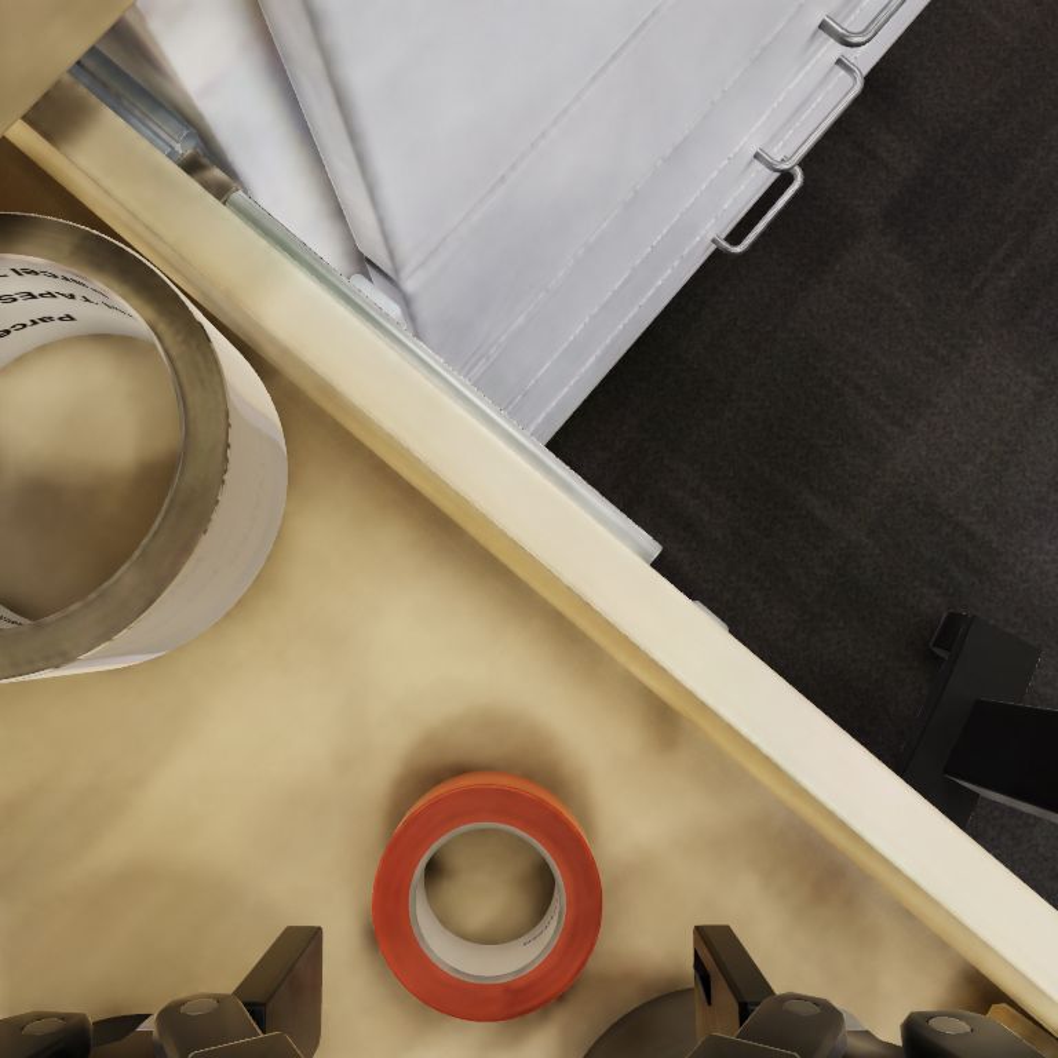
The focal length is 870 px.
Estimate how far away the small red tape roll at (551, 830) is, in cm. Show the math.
Actual size ≈ 5.2 cm
Opposite edges: (371, 896), (602, 896)
Size in the image = 602 − 371 = 231 px
Depth = focal length × actual size / size in the image = 870 × 5.2 / 231 = 19.6 cm
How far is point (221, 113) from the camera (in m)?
0.18
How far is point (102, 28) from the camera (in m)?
0.11
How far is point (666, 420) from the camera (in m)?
0.97
